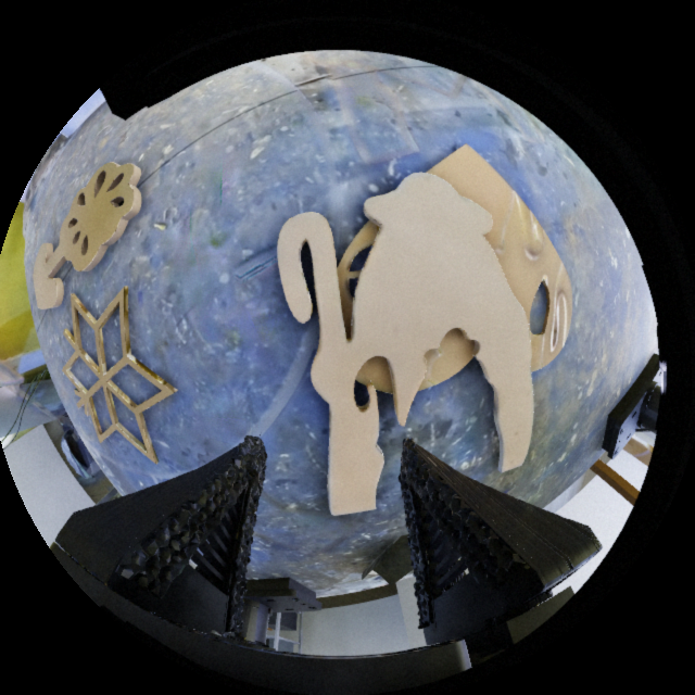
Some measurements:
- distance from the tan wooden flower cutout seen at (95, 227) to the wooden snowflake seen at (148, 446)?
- Roughly 0.176 m in a straight line.
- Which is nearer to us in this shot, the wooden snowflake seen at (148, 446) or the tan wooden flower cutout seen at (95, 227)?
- The tan wooden flower cutout.
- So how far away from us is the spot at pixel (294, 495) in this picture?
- 0.163 m, roughly.
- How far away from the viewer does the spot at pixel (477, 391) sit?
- Roughly 0.152 m from the viewpoint.
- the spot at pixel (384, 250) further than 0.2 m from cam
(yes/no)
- no
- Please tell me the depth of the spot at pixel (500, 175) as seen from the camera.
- Around 0.114 m.
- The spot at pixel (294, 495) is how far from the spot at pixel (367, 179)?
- Just about 0.219 m.
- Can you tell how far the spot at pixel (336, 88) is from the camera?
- 0.099 m.
